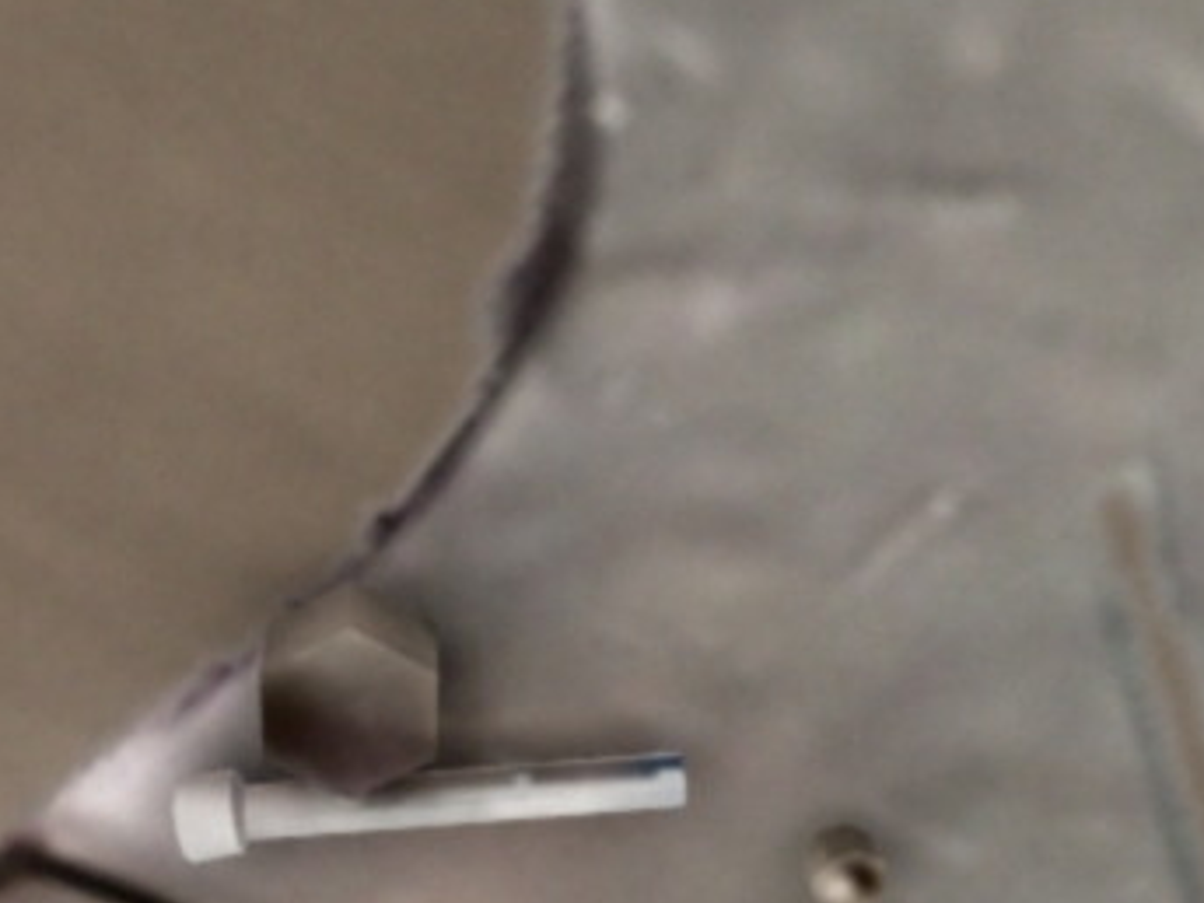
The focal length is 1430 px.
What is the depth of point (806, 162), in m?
0.12
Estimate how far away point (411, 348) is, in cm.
12.3
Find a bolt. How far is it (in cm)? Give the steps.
Pixel: (579, 785)
Endpoints: (175, 820), (682, 762)
Apparent span = √((682 − 175)² + (820 − 762)²) = 510 px
Real span ≈ 4.9 cm
Depth = focal length × real span ÷ apparent span = 1430 × 4.9 ÷ 510 = 13.7 cm
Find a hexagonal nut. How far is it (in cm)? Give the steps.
Pixel: (365, 687)
Endpoints: (348, 581), (348, 797)
Apparent span = 797 − 581 = 216 px
Real span ≈ 2.0 cm
Depth = focal length × real span ÷ apparent span = 1430 × 2.0 ÷ 216 = 13.2 cm
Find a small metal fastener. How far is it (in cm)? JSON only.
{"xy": [855, 855], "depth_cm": 14.3}
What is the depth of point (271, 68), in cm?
11.3
